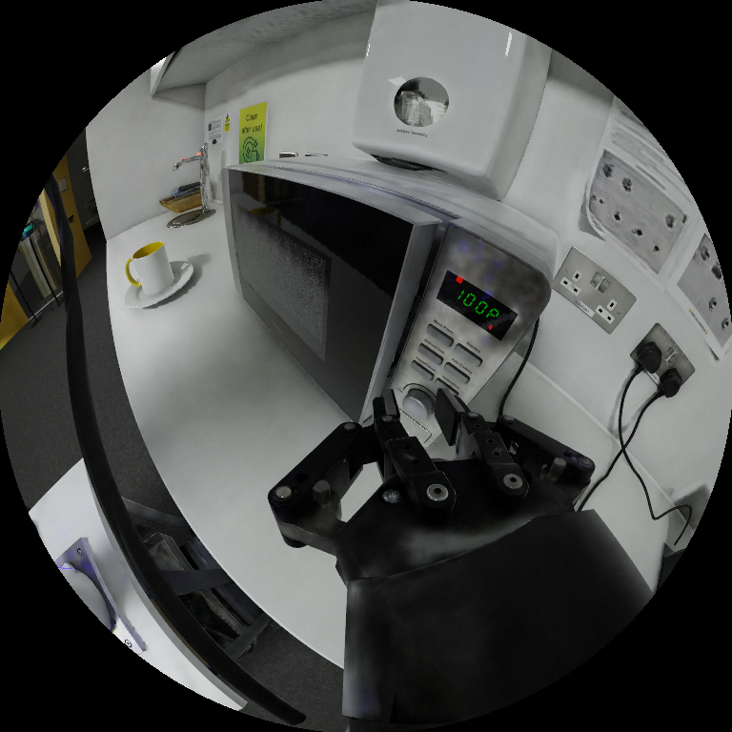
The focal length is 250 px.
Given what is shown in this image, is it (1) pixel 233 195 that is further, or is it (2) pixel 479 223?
(1) pixel 233 195

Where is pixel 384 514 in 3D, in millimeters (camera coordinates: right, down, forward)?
(6, 45, 68)

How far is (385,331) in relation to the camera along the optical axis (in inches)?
7.11

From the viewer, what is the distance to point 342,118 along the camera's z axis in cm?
37.3

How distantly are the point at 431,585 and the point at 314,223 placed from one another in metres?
0.216

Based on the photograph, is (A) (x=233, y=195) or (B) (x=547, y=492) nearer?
(B) (x=547, y=492)

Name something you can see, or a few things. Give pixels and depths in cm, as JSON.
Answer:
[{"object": "microwave", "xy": [340, 303], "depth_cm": 20.4}, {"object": "wall socket", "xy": [612, 306], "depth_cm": 27.2}, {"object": "white plate", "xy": [134, 297], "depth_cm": 38.9}, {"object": "white mug", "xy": [156, 264], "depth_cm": 37.3}, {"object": "black plug", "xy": [651, 355], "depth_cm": 22.9}]

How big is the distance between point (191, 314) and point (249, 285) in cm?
15.4

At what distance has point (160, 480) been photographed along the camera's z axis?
88.4 centimetres

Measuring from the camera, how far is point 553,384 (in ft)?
1.391

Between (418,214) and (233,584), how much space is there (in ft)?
4.046

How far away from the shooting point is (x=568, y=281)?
313 mm

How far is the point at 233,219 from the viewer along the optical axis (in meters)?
0.298

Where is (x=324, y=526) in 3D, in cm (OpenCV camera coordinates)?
(-1.3, 5.1, 6.9)

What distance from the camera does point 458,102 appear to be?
0.565 ft

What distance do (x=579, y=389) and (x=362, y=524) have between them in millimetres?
541

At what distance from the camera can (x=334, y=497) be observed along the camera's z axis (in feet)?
0.268

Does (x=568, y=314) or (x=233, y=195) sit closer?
(x=233, y=195)
